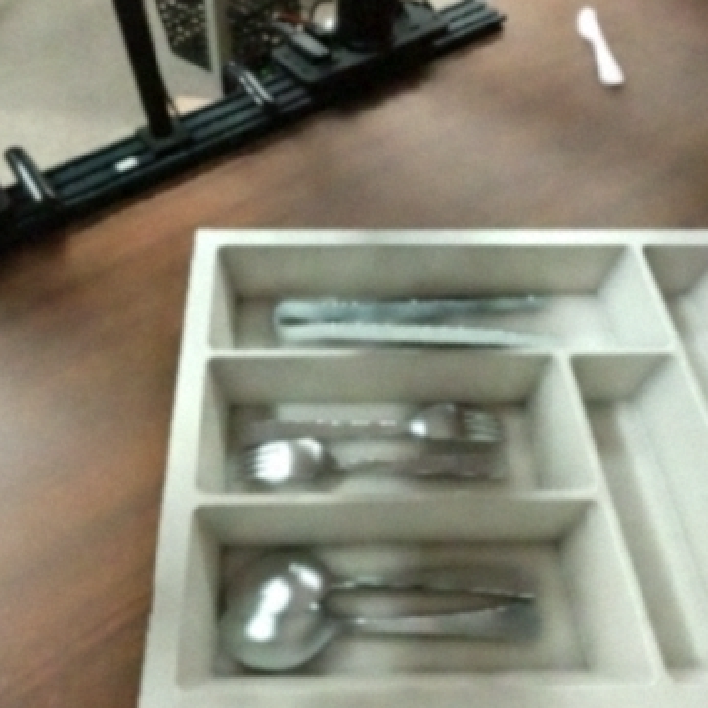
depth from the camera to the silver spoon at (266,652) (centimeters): 31.0
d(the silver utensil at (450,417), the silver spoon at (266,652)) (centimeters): 19.0
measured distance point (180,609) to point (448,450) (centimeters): 20.6
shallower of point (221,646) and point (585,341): point (221,646)
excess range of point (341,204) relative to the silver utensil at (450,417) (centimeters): 14.0
